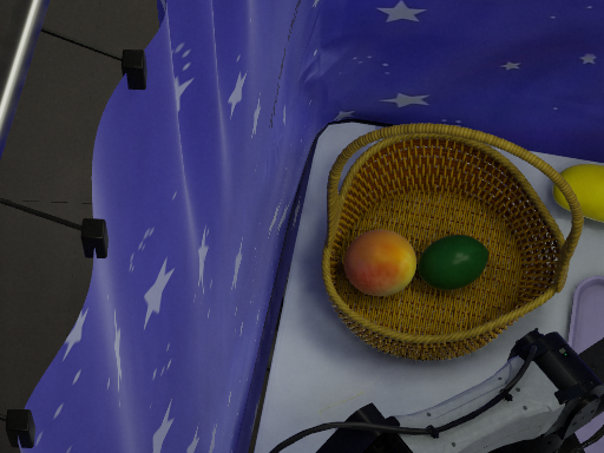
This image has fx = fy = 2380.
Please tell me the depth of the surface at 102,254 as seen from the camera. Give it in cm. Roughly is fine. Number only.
142
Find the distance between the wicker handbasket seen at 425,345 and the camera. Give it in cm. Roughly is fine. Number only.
244
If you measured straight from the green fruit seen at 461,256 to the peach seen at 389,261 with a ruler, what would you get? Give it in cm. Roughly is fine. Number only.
8
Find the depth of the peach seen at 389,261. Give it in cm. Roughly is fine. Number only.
247
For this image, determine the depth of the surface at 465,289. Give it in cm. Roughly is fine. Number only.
252
